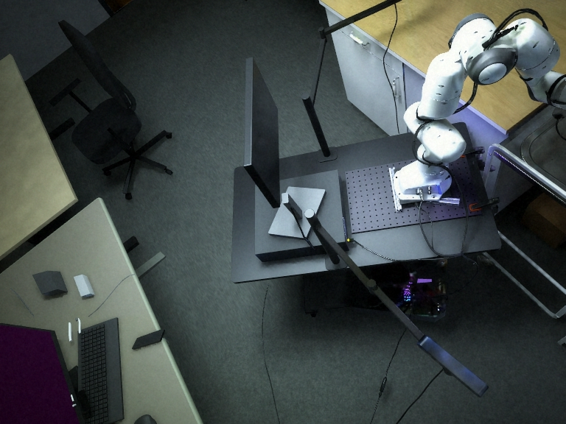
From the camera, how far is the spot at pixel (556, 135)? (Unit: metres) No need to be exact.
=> About 1.6 meters.
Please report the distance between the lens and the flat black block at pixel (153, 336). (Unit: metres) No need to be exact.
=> That's 1.8 meters.
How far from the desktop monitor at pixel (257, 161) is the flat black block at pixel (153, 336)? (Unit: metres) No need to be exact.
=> It comes to 1.0 meters.
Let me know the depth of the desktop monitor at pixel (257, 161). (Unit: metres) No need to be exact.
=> Close to 1.4 meters.
